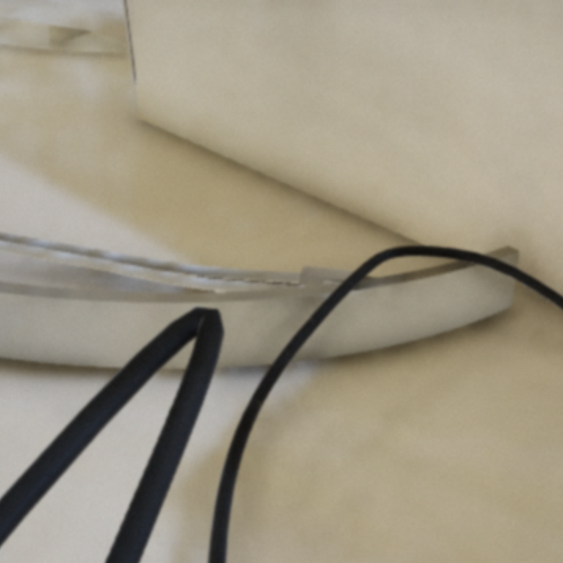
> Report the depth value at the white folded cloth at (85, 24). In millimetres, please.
About 643 millimetres.
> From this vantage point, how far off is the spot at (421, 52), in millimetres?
Maybe 325 millimetres.
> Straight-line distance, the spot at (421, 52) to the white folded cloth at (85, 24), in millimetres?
They're about 385 millimetres apart.
